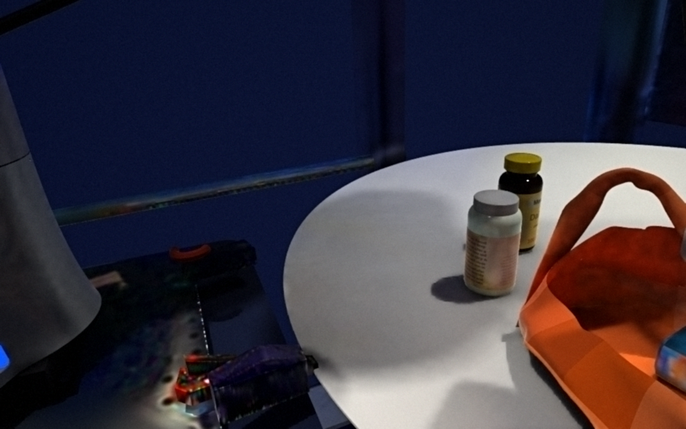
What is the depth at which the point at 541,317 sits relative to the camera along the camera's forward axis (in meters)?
0.364

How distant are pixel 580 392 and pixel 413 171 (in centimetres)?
57.1

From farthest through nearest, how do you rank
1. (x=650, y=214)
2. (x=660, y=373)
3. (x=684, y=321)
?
1. (x=650, y=214)
2. (x=684, y=321)
3. (x=660, y=373)

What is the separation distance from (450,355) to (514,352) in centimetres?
5.3

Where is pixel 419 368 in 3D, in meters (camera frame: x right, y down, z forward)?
(0.062, 0.125, 0.382)

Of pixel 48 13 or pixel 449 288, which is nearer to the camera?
pixel 449 288

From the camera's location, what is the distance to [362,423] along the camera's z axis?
33.4 cm

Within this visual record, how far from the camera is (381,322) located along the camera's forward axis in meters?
0.440

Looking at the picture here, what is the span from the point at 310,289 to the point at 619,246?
0.951 ft

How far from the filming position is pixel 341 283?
50.8cm

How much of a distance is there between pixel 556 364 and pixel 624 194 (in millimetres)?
478

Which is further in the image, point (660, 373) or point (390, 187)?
point (390, 187)

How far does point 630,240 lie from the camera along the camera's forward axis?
1.254 ft

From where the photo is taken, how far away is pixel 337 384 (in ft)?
1.215

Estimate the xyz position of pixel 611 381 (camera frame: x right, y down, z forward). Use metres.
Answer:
(0.169, 0.104, 0.296)

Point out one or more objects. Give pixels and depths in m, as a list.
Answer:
- bottle (481,261): 0.458 m

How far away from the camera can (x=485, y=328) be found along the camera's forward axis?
0.425 metres

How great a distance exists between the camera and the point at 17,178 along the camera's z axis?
0.340 metres
